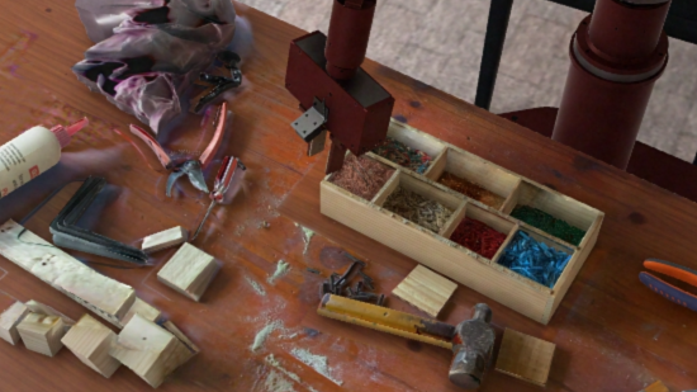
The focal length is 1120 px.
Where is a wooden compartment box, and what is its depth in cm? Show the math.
Pixel: (511, 288)
Opposite edges: (430, 267), (484, 160)
Span in the image = √((484 − 430)² + (267 − 160)²) = 120 px
Actual span ≈ 15.5 cm
Depth = focal length × actual span / span in the image = 1120 × 15.5 / 120 = 144.7 cm
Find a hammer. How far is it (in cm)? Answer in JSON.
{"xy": [475, 346], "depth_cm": 127.4}
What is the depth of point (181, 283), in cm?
137.8
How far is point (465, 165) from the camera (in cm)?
143.4
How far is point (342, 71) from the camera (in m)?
1.275
